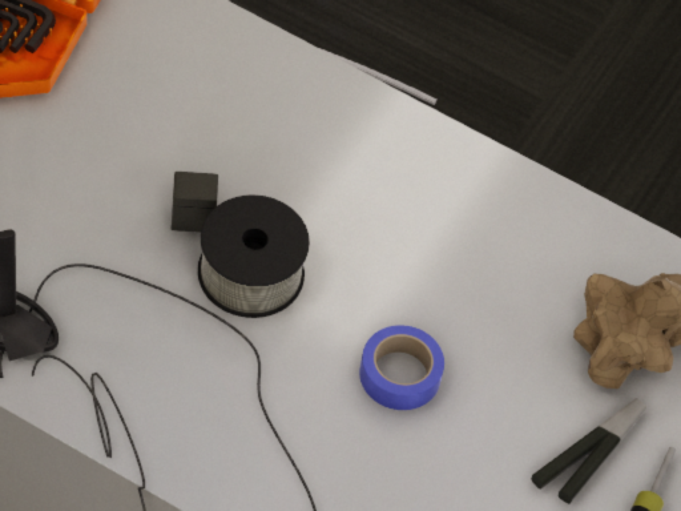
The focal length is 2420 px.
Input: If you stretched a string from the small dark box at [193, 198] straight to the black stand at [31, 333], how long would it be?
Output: 0.17 m
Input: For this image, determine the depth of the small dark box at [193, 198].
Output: 1.97 m
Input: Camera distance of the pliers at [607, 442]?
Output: 1.92 m
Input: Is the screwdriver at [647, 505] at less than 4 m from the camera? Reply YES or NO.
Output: YES
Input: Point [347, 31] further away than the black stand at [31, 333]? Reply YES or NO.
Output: YES
